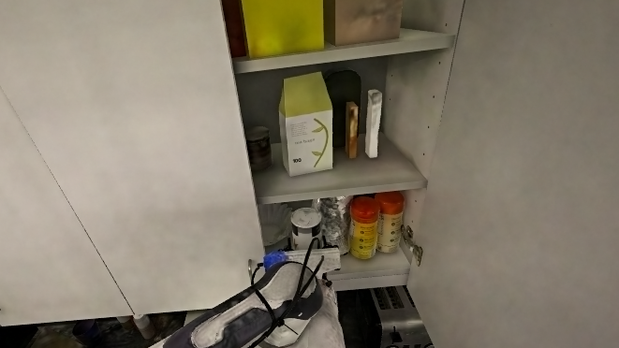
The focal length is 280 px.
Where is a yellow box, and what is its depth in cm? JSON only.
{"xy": [279, 10], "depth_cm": 47.5}
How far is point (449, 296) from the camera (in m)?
0.563
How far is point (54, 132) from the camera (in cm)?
52.8
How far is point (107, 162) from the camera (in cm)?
56.2
